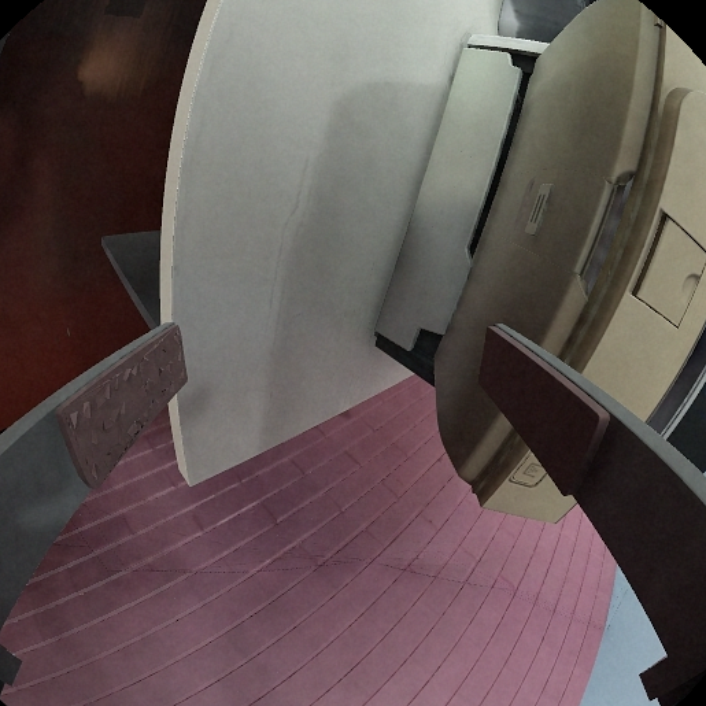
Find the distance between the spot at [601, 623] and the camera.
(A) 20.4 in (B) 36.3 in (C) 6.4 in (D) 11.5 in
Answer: A
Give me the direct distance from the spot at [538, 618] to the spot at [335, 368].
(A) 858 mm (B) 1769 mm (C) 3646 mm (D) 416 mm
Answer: A
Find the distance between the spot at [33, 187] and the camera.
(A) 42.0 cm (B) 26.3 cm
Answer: A
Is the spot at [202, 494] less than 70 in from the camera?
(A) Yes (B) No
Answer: A
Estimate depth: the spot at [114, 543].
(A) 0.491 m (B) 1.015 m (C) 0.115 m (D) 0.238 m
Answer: A
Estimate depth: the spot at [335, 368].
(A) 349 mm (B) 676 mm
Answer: A
